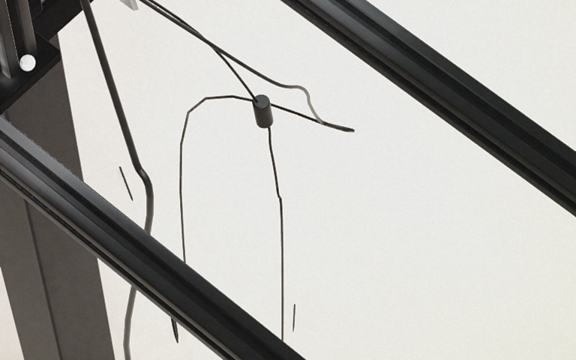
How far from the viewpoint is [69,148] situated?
1486 mm

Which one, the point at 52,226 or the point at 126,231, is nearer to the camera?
the point at 126,231

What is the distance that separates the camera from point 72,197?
3.682 ft

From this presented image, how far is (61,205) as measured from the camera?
1113 millimetres

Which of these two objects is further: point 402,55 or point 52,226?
point 52,226

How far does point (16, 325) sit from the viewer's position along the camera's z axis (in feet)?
5.61

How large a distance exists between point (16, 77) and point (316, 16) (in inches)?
6.13

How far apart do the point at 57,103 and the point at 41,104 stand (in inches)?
0.70

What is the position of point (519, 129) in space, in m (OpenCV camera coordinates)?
(0.114, -0.025, 1.137)

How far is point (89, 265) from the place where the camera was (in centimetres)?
162.6

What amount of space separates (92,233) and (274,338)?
0.340 feet

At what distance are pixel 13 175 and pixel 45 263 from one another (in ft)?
1.46

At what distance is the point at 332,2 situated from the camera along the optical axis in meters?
1.18

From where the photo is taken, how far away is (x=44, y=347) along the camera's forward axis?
5.571 ft

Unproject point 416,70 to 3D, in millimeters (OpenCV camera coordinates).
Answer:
(64, -55, 1149)

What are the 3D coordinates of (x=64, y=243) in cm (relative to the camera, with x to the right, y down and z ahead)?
(-15.1, 4.3, 156.9)

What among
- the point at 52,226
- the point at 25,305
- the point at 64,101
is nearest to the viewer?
the point at 64,101

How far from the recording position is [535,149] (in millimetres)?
1133

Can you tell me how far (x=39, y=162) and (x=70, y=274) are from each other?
1.604ft

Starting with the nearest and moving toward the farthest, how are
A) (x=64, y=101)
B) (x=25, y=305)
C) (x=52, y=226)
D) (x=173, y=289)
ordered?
(x=173, y=289) < (x=64, y=101) < (x=52, y=226) < (x=25, y=305)

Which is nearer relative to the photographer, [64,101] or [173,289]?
[173,289]

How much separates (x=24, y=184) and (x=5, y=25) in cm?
7.8

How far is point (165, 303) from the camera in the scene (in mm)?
1104
